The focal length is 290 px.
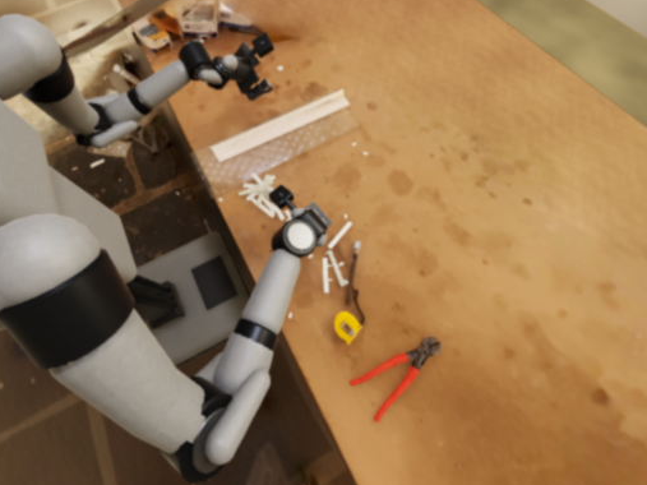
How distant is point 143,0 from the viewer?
0.885 meters

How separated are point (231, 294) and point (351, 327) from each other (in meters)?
0.727

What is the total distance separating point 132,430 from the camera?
0.883 feet

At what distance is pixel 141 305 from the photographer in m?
0.847

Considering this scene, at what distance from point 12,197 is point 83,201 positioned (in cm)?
23.9

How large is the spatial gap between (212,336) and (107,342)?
1.091 m

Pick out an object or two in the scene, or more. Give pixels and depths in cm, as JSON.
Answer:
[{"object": "red handled cutting pliers", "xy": [433, 347], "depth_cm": 74.9}, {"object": "cream moulding strip", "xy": [225, 153], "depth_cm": 80.3}, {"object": "translucent patterned sheet", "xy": [322, 128], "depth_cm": 88.5}, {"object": "flat box", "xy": [229, 23], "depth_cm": 93.3}]

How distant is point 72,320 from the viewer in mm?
193

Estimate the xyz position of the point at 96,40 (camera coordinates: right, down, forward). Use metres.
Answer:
(-0.839, -0.744, 0.832)

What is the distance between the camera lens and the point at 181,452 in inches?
12.05

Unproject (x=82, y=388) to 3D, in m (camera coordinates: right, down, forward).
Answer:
(-0.203, 0.122, 0.220)

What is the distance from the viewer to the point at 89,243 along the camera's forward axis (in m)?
0.208

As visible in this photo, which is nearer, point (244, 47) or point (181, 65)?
point (181, 65)

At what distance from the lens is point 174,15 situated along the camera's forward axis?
90.2cm

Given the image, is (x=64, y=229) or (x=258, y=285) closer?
(x=64, y=229)

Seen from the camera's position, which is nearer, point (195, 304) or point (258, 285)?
point (258, 285)

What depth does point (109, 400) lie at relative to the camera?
23.6cm

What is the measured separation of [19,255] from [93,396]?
0.449 ft
